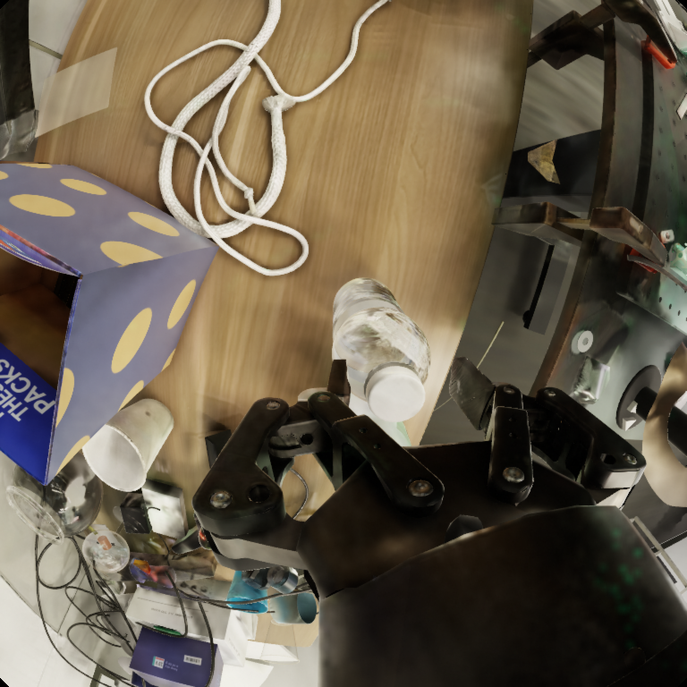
depth to the spot at (555, 421) (millimetres) = 122
est. distance the spot at (313, 556) to the spot at (120, 72) (millimetres) = 480
the thin white rope at pixel (215, 146) to the spot at (555, 421) straight line (millimetres) = 354
the translucent strip at pixel (58, 105) depth from viewpoint (millimetres) = 230
